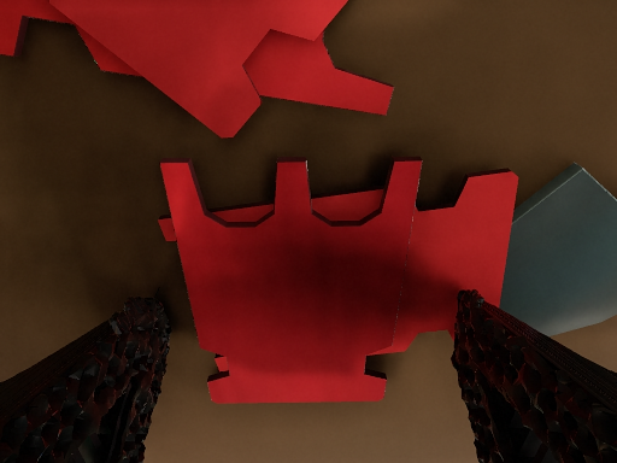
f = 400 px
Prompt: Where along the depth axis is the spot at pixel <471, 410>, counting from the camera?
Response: 8.9 centimetres

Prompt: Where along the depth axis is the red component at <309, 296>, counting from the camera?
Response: 9.4 centimetres

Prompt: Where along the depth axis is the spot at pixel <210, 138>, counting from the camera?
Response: 7.9 centimetres

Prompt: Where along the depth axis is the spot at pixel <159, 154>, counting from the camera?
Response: 8.0 centimetres

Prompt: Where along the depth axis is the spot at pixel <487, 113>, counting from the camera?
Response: 8.0 centimetres

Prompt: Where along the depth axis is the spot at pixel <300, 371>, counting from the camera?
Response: 10.9 centimetres

